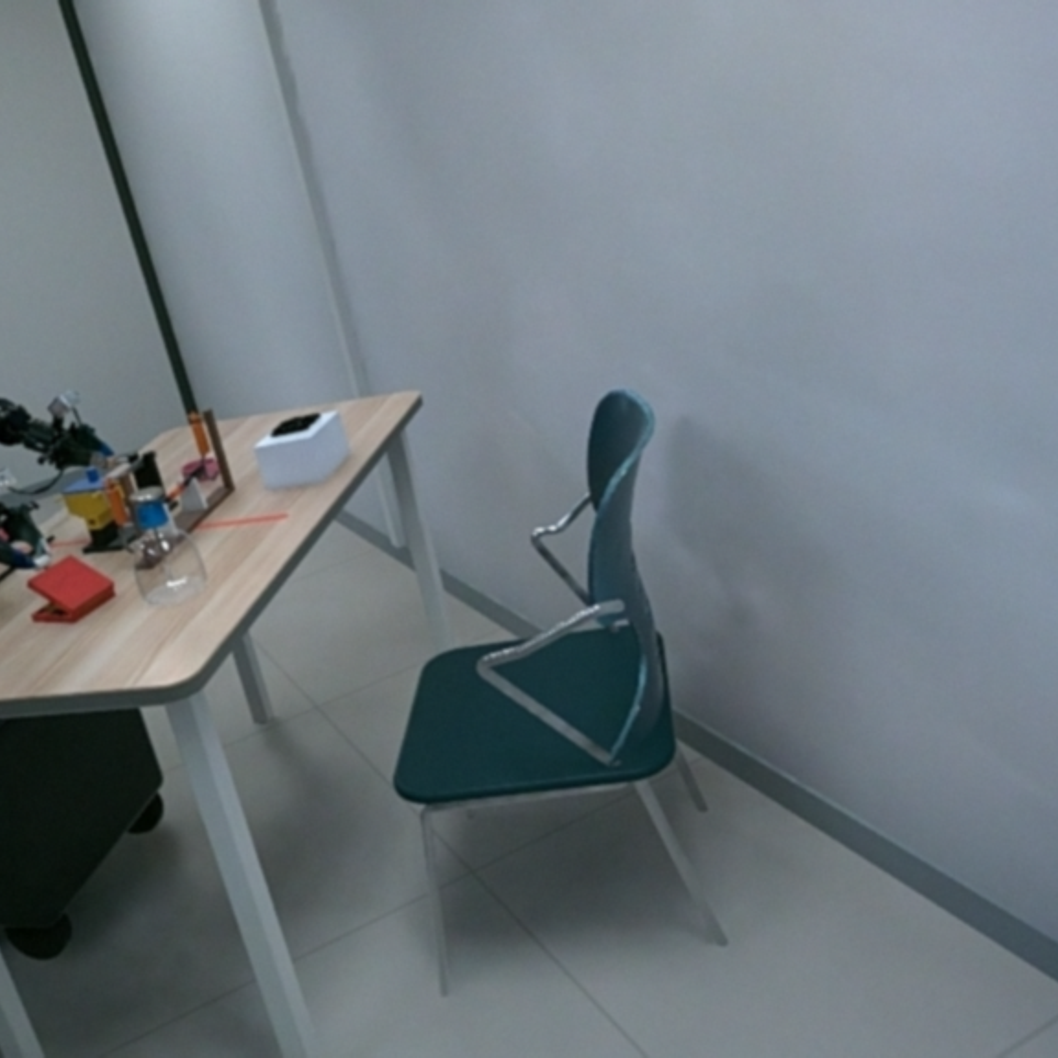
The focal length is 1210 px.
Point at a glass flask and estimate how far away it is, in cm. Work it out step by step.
Pixel: (177, 562)
Opposite edges: (154, 527), (180, 605)
Size in the image = sqrt((180 - 154)**2 + (605 - 527)**2) = 82 px
Real size ~ 11.4 cm
Distance = focal length * real size / size in the image = 1210 * 11.4 / 82 = 168.2 cm
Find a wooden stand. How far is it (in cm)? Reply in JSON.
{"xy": [195, 513], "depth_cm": 201.5}
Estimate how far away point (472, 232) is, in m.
2.419
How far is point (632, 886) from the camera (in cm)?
200.1
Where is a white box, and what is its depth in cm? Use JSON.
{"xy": [315, 463], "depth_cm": 203.8}
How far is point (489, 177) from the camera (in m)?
2.278
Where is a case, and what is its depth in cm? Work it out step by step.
Pixel: (52, 585)
Opposite edges: (29, 589), (113, 589)
Size in the image = 113 - 29 = 84 px
Real size ~ 11.6 cm
Distance = focal length * real size / size in the image = 1210 * 11.6 / 84 = 167.1 cm
